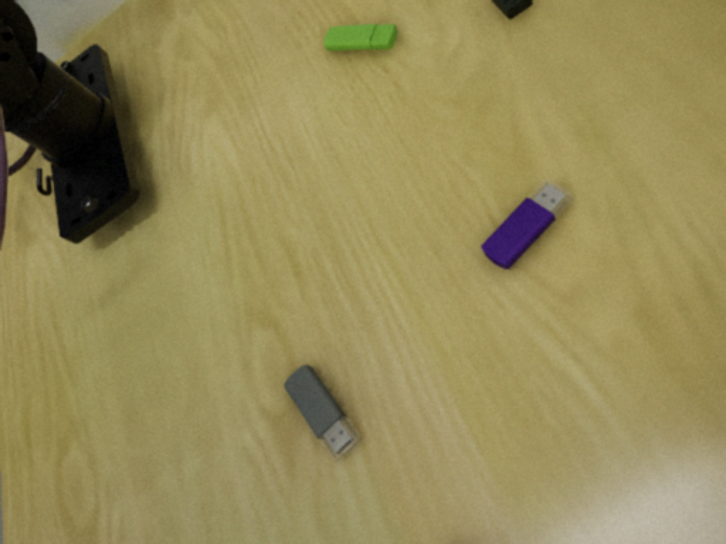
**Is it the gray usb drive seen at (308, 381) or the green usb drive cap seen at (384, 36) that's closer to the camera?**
the gray usb drive

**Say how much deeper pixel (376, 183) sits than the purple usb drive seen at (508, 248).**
about 6.1 centimeters

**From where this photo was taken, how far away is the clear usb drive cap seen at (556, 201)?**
about 28.4 centimeters

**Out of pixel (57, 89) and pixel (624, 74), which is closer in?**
pixel (624, 74)

